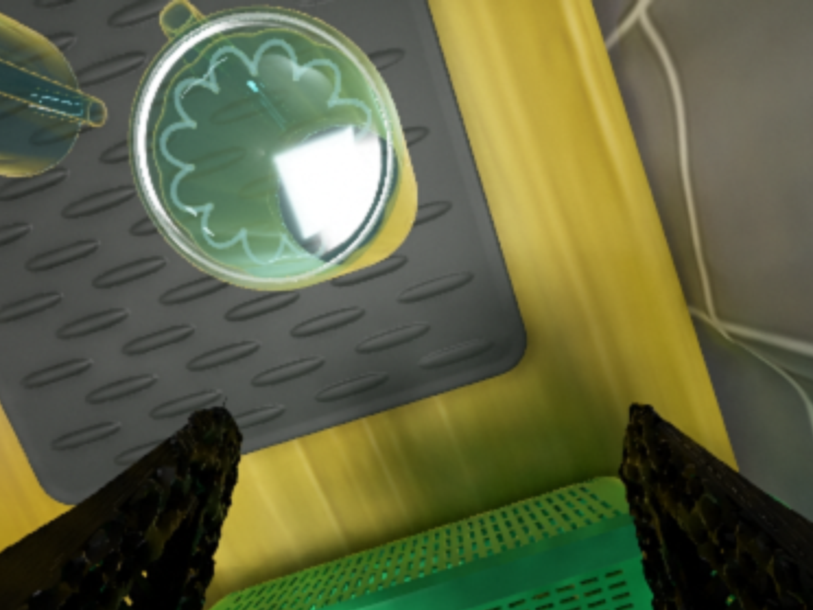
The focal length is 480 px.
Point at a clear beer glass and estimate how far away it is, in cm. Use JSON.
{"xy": [267, 114], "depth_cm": 12.3}
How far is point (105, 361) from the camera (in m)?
0.274
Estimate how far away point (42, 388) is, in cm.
27.6
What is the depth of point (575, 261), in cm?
26.8
